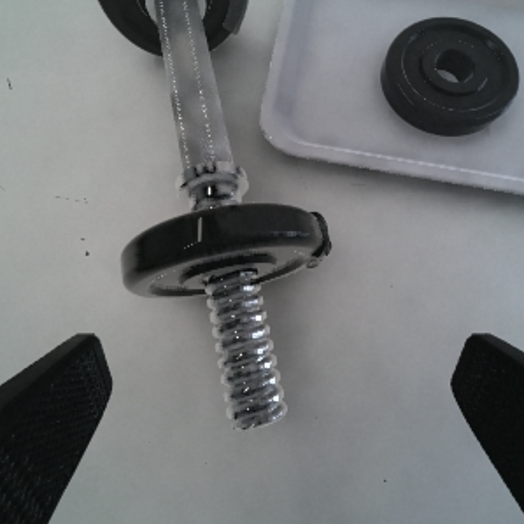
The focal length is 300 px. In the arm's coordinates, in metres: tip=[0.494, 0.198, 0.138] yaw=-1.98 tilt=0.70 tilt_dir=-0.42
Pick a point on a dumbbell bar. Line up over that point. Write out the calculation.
Dumbbell bar: at (212, 163)
Going straight down, the gripper lands at: (270, 349)
Offset right in the picture ≈ -0.028 m
Offset up in the picture ≈ 0.087 m
Picture right, in the arm's axes = (cos(yaw), sin(yaw)) = (cos(-1.98), sin(-1.98)) = (-0.398, -0.917)
Picture up, in the arm's axes = (-sin(yaw), cos(yaw)) = (0.917, -0.398)
Move = offset right × picture right + offset up × picture up = -0.028 × (-0.398, -0.917) + 0.087 × (0.917, -0.398) = (0.091, -0.009) m
Target = tip + move = (0.494, 0.198) + (0.091, -0.009) = (0.585, 0.189) m
Length of the move = √(0.091² + (-0.009)²) = 0.091 m
Already lined up (within 0.02 m)? 0.091 ≥ 0.02, so no
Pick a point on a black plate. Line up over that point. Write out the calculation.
Black plate: at (230, 239)
Going straight down, the gripper lands at: (270, 349)
Offset right in the picture ≈ -0.016 m
Offset up in the picture ≈ 0.040 m
Picture right, in the arm's axes = (cos(yaw), sin(yaw)) = (cos(-1.98), sin(-1.98)) = (-0.398, -0.917)
Picture up, in the arm's axes = (-sin(yaw), cos(yaw)) = (0.917, -0.398)
Move = offset right × picture right + offset up × picture up = -0.016 × (-0.398, -0.917) + 0.040 × (0.917, -0.398) = (0.043, -0.001) m
Target = tip + move = (0.494, 0.198) + (0.043, -0.001) = (0.537, 0.197) m
Length of the move = √(0.043² + (-0.001)²) = 0.043 m
Already lined up (within 0.02 m)? 0.043 ≥ 0.02, so no
